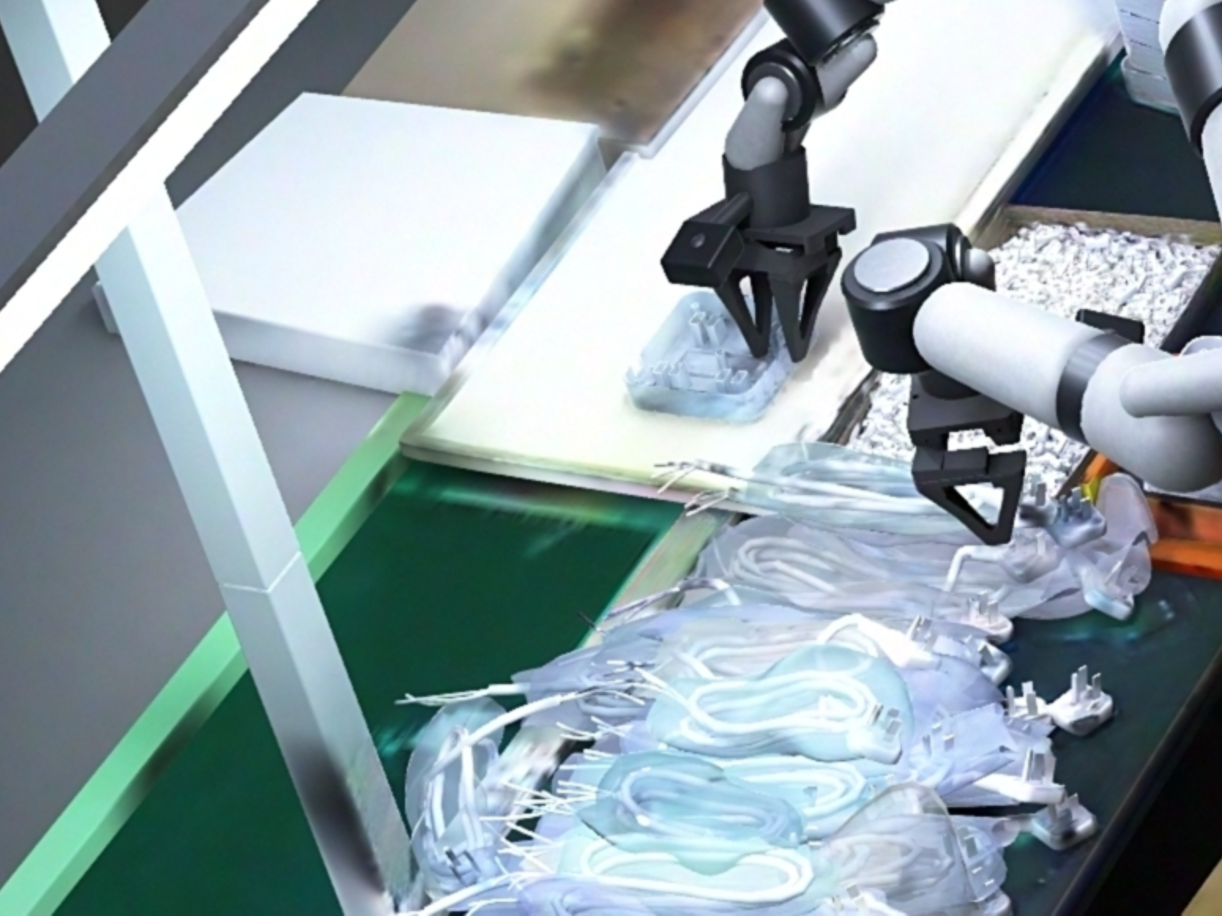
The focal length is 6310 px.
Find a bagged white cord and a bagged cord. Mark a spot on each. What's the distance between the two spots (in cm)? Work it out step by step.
Bagged white cord: at (804, 480), depth ≈ 407.8 cm
Bagged cord: at (702, 719), depth ≈ 392.3 cm
Difference in the image plane ≈ 16.1 cm
Depth difference = 407.8 - 392.3 = 15.5 cm
Straight-line distance = sqrt(difference in the image plane^2 + depth difference^2) = sqrt(16.1^2 + 15.5^2) = 22.3 cm
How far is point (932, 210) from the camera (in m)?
4.422
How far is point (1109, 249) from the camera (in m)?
4.337
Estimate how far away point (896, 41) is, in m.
4.605
